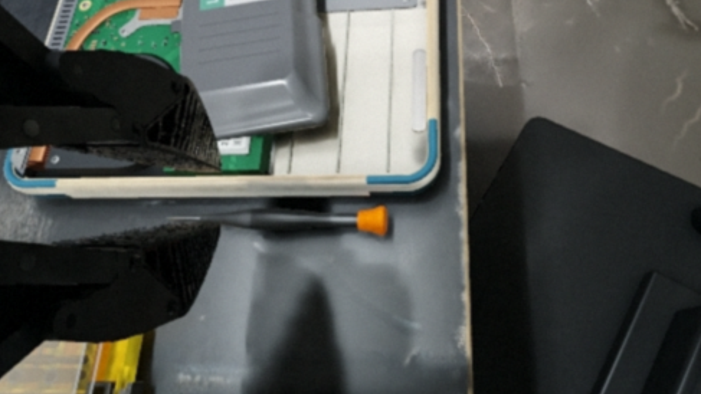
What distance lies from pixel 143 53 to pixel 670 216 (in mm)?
725

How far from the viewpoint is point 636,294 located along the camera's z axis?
626 mm

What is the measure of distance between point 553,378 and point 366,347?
1.701 ft

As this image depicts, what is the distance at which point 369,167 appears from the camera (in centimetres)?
23.6

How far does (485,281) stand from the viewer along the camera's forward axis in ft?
2.22

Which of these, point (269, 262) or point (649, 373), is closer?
point (269, 262)

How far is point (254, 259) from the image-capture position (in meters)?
0.24

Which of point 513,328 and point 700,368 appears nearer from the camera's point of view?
point 700,368

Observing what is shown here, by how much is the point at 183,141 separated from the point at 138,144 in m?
0.02

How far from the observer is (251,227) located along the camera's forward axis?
0.24m

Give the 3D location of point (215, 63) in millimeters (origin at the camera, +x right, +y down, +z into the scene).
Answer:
(-69, -69, 241)

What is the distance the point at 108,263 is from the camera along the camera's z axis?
0.385ft

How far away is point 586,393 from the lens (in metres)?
0.60

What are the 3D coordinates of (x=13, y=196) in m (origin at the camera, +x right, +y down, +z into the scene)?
(-0.194, 0.000, 0.279)

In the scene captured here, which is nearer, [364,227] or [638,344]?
[364,227]

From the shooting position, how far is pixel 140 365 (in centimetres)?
23.2

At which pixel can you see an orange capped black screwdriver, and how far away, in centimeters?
[251, 217], 23.7 centimeters

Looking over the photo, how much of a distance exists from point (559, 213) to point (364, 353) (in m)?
0.57
